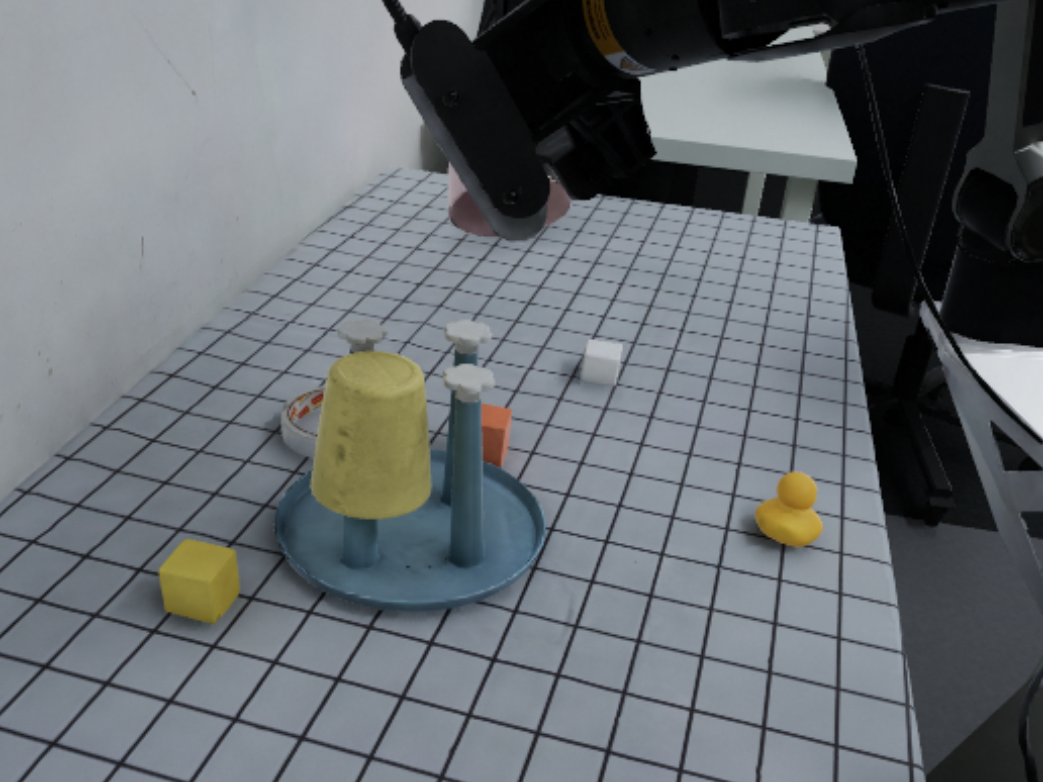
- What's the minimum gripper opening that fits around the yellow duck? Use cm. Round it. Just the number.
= 5
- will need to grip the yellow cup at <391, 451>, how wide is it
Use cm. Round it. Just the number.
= 7
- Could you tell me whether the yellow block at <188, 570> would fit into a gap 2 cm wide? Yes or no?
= no
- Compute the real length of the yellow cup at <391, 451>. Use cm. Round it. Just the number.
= 10
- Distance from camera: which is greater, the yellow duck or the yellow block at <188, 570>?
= yellow duck
